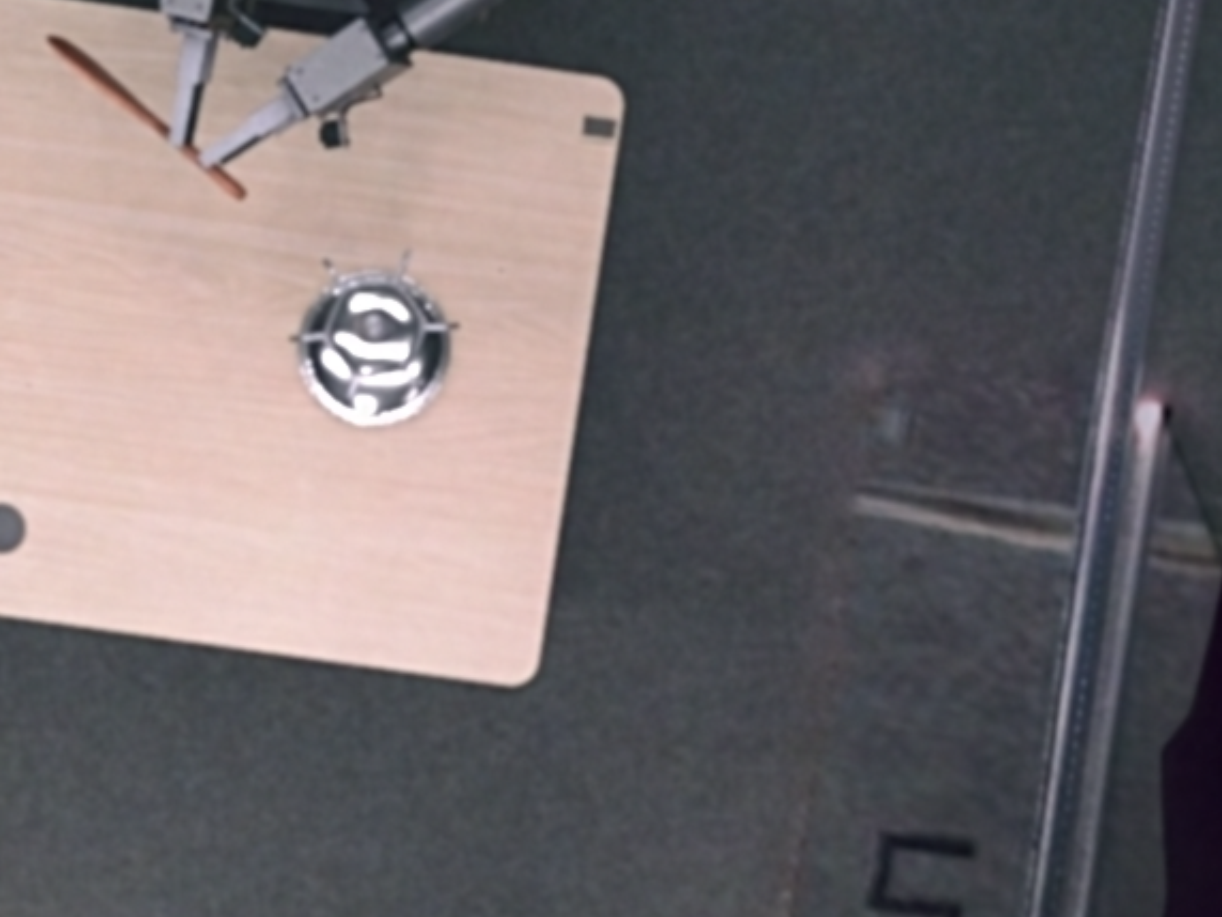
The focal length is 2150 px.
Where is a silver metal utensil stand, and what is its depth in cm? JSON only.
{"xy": [353, 330], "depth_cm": 172.2}
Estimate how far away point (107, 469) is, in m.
2.136
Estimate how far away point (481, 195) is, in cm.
210.1
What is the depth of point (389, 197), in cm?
210.4
